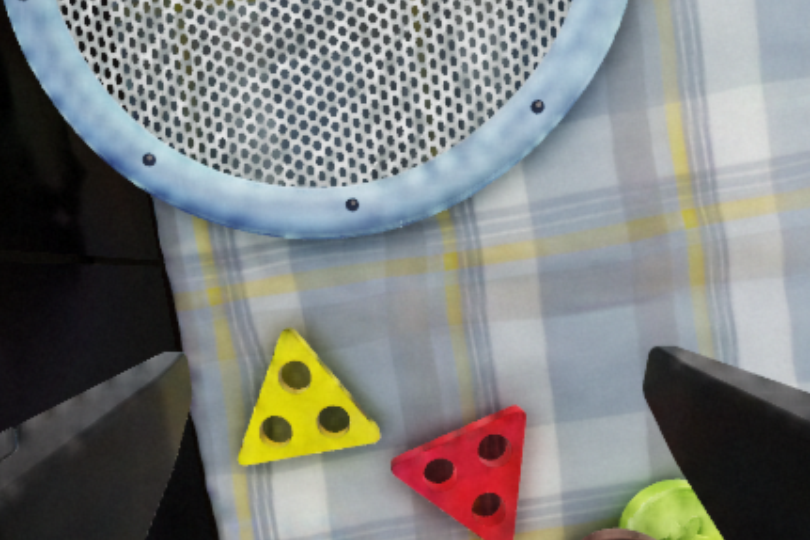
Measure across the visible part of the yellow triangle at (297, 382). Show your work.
True size ≈ 4.7 cm
Edges: (288, 327), (310, 453)
Size in pixels = sqrt((310 - 288)^2 + (453 - 327)^2) = 128 px
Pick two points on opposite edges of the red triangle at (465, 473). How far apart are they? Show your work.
True size ≈ 4.7 cm
Edges: (391, 466), (520, 479)
Size in pixels = sqrt((520 - 391)^2 + (479 - 466)^2) = 130 px
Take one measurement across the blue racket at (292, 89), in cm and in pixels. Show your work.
True size ≈ 18.8 cm
Edges: (43, 89), (584, 89)
Size in pixels = 584 - 43 = 541 px
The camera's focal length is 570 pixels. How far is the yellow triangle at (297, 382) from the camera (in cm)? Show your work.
Depth = focal length * true size / size in pixels = 570 * 4.7 / 128 = 20.9 cm
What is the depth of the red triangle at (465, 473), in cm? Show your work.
Depth = focal length * true size / size in pixels = 570 * 4.7 / 130 = 20.6 cm
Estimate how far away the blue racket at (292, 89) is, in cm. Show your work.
Depth = focal length * true size / size in pixels = 570 * 18.8 / 541 = 19.8 cm
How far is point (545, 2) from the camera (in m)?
0.200
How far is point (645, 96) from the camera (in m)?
0.208
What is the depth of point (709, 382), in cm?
8.8
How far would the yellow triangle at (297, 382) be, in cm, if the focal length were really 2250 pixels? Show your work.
Depth = focal length * true size / size in pixels = 2250 * 4.7 / 128 = 82.6 cm
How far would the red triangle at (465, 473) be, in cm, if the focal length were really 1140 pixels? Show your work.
Depth = focal length * true size / size in pixels = 1140 * 4.7 / 130 = 41.2 cm
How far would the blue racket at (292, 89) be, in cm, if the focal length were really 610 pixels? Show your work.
Depth = focal length * true size / size in pixels = 610 * 18.8 / 541 = 21.2 cm
